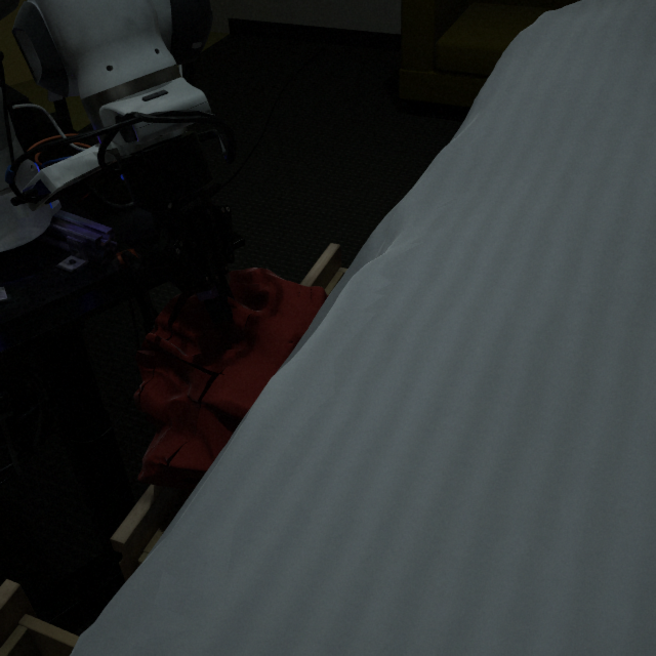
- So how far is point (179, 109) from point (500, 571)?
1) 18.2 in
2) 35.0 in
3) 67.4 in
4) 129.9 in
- 1)
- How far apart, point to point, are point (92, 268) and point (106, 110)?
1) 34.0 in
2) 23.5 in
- 2)
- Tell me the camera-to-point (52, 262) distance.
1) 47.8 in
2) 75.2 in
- 1)
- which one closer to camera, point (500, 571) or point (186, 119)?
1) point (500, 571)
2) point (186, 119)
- 1)
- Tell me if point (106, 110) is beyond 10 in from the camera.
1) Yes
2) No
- 1)
